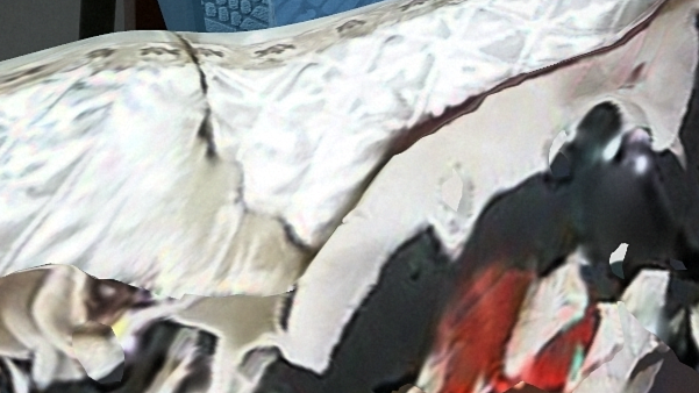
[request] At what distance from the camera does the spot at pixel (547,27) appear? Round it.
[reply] About 247 cm
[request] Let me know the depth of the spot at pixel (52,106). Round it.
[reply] About 239 cm
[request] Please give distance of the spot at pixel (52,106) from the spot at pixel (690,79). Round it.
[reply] About 40 cm
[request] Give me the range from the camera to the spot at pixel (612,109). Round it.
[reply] About 238 cm
